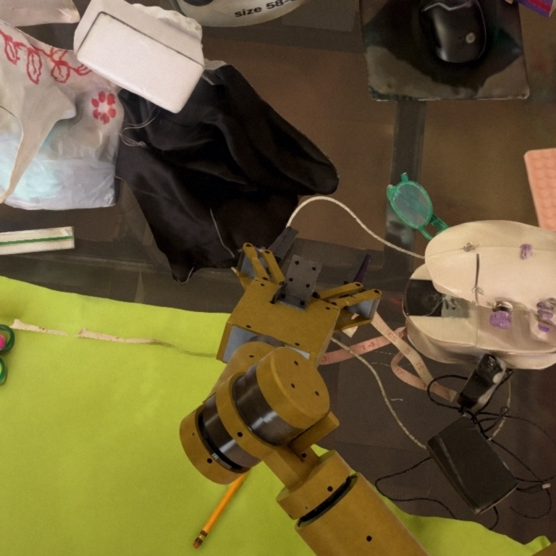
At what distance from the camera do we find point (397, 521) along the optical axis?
1275 millimetres

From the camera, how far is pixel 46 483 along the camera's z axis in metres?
1.666

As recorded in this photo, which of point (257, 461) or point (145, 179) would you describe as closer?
point (257, 461)

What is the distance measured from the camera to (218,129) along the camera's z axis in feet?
5.699

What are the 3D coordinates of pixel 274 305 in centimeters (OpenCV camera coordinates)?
(-0.3, 2.4, 146.8)

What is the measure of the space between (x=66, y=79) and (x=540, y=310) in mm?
532

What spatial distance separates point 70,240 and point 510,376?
0.480m

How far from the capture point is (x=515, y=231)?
1.577 m

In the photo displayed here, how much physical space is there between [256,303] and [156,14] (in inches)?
16.49

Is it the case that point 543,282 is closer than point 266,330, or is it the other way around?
point 266,330

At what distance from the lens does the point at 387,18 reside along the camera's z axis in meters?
1.896

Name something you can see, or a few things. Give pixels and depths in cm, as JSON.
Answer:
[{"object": "black computer mouse", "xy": [446, 24], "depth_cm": 185.9}, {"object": "green eyeglasses", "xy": [401, 197], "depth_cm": 178.1}, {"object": "yellow pencil", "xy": [203, 533], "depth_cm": 163.8}, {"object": "white rectangular block", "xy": [100, 35], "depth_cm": 166.3}, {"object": "black power adapter", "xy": [488, 469], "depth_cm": 164.6}]

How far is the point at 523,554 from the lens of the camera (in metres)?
1.628

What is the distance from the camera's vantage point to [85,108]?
1752 mm

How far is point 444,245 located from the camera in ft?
5.195

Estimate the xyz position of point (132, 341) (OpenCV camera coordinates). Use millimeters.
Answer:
(-149, 65, 1727)

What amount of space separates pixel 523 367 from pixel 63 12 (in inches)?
23.86

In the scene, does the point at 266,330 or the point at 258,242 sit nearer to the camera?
the point at 266,330
